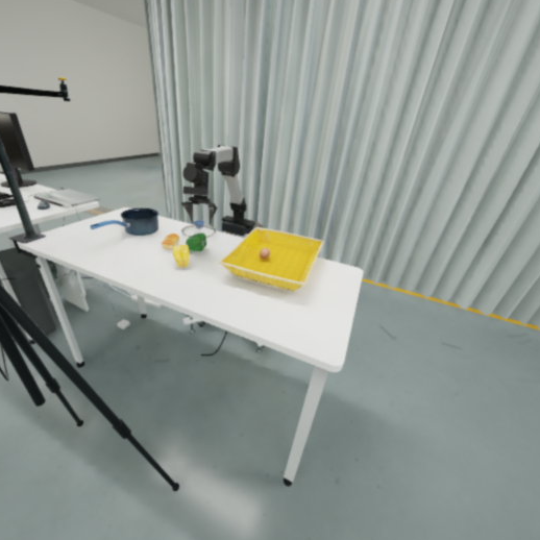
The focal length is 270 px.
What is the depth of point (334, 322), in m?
0.848
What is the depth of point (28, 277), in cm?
154.0
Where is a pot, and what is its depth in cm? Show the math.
Location: (131, 226)
Endpoints: (100, 222), (158, 222)
Apparent span = 158 - 100 = 58 px
Physical span ≈ 25.6 cm
Depth = focal length × physical span / apparent span = 270 × 25.6 / 58 = 119.2 cm
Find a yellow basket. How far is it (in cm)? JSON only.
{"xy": [283, 252], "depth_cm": 122.1}
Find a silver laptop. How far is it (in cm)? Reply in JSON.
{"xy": [69, 200], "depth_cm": 160.1}
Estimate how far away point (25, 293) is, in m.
1.548
